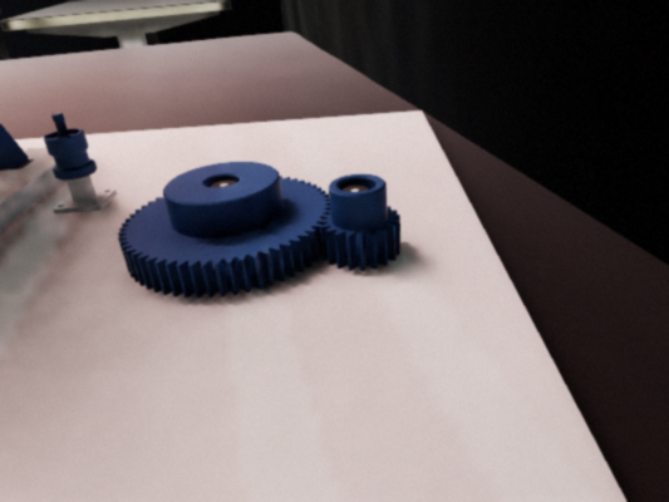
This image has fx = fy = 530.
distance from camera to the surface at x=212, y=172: 6 inches
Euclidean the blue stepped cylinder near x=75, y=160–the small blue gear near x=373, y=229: 5 inches
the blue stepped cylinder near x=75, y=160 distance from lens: 8 inches
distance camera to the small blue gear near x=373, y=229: 6 inches
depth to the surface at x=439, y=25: 42 inches
